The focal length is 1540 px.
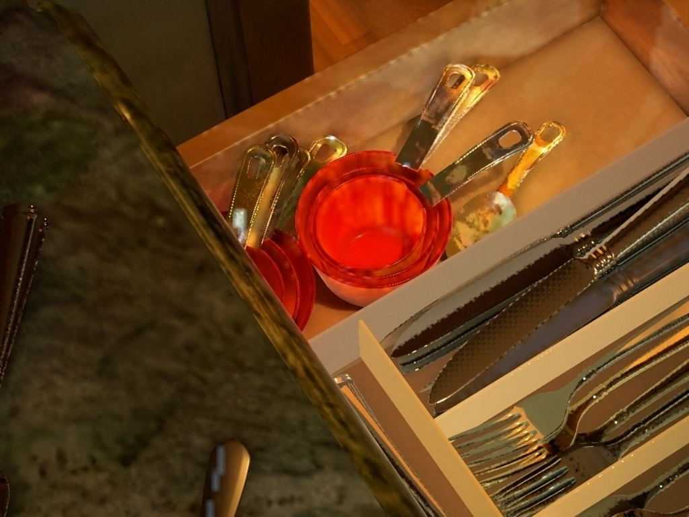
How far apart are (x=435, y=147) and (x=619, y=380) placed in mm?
166

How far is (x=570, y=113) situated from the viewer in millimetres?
934

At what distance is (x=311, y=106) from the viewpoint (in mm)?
862

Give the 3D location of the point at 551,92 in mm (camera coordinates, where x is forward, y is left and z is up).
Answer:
(942, -126, 101)

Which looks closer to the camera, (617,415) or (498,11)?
(617,415)

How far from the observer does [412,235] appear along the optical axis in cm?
87.7

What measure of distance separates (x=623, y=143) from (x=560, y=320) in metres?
0.140

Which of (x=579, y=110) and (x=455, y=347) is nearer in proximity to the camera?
(x=455, y=347)

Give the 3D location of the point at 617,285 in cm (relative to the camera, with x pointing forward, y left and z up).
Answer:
(84.7, -15.0, -1.5)

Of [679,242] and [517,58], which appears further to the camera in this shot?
[517,58]

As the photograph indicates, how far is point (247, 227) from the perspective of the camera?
0.835 metres

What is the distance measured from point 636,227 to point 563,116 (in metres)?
0.107

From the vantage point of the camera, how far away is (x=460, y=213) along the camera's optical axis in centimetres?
89.2

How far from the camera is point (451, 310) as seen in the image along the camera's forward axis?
0.849 meters

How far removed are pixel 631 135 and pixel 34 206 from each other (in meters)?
0.380

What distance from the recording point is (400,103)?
0.915m

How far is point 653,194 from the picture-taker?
0.873 m

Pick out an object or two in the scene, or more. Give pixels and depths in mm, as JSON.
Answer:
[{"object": "knives", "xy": [566, 281], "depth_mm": 847}, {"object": "dinner fork", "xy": [584, 460], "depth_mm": 814}, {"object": "measuring cups", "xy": [243, 209], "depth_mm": 837}]
